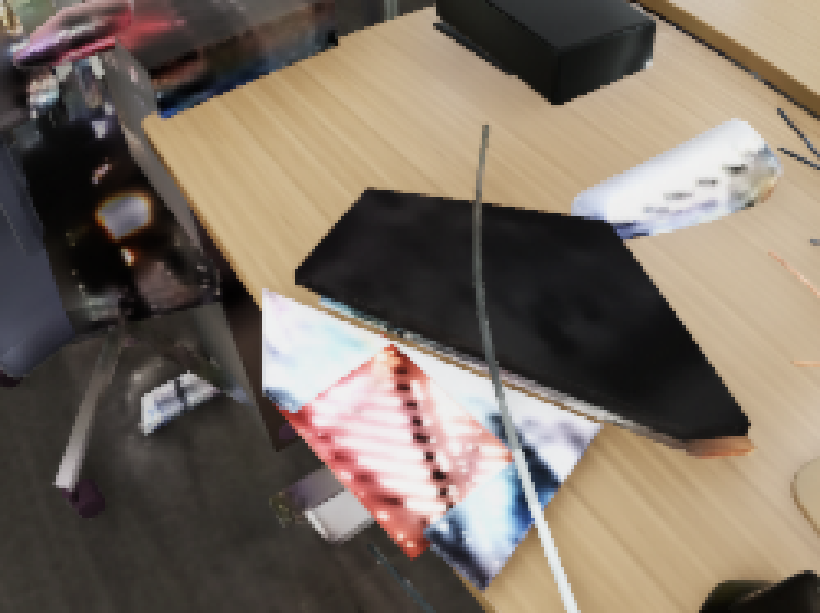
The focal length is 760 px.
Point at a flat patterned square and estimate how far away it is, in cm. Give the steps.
Position in the image: (418, 427)
Edges: (344, 487), (447, 393)
Size in pixels = √((447 - 344)² + (487 - 393)²) = 139 px
Real size ≈ 9.8 cm
Distance = focal length · real size / size in pixels = 760 · 9.8 / 139 = 53.6 cm
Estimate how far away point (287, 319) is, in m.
0.572
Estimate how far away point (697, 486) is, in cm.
48.6
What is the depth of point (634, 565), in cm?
45.2
